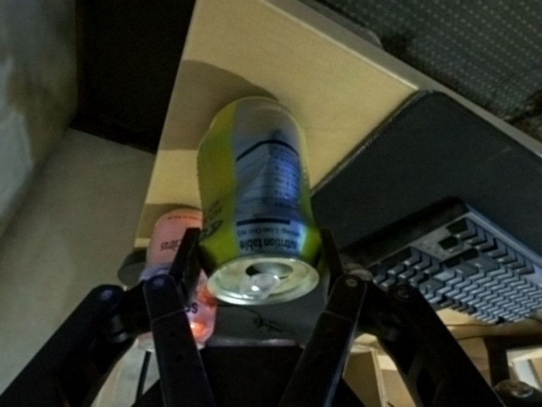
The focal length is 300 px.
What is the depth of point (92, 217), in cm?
90.3
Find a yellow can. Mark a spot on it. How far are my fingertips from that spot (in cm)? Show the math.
Where the fingertips would meet: pixel (260, 234), depth ≈ 16.9 cm
Yellow can: pixel (253, 180), depth ≈ 13.8 cm
Forward = object depth - fingertip depth = 13.8 - 16.9 = -3.1 cm
Right of the fingertips ≈ -0.2 cm
Down from the fingertips ≈ -2.8 cm
Straight-line distance = √(forward² + right² + down²) = √((-3.1)² + (-0.2)² + (-2.8)²) = 4.2 cm
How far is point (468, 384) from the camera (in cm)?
8.4
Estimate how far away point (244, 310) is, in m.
0.543
